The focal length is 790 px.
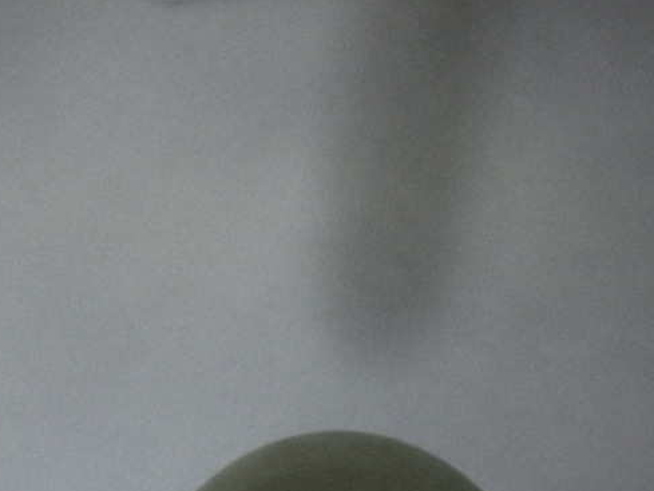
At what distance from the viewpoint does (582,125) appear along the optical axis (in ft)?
1.208

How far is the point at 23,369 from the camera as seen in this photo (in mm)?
342

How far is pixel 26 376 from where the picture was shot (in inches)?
13.45

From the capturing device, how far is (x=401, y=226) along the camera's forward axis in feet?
1.171

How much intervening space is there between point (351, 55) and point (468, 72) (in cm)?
5.6

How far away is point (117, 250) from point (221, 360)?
2.73 inches

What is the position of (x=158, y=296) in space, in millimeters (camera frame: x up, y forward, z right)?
(-23, 350, -75)

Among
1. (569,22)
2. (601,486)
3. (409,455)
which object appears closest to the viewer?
(409,455)

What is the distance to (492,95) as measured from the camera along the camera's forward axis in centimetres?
37.2

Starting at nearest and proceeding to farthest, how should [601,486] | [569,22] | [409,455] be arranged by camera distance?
[409,455], [601,486], [569,22]

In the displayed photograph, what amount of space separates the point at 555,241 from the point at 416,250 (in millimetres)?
63

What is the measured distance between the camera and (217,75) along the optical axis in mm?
376

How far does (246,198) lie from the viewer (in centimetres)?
36.1

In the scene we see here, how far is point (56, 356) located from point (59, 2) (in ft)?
0.566

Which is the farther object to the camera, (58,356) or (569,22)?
(569,22)

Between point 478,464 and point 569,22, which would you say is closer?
point 478,464

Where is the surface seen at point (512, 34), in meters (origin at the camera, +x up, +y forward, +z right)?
(0.101, 0.380, 0.089)

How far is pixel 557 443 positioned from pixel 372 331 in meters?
0.092

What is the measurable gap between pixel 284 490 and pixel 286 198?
0.255 meters

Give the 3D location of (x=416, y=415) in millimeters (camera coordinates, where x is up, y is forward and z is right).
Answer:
(-73, 336, 39)

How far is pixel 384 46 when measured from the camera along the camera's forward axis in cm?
37.9

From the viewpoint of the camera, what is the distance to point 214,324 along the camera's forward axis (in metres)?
0.347
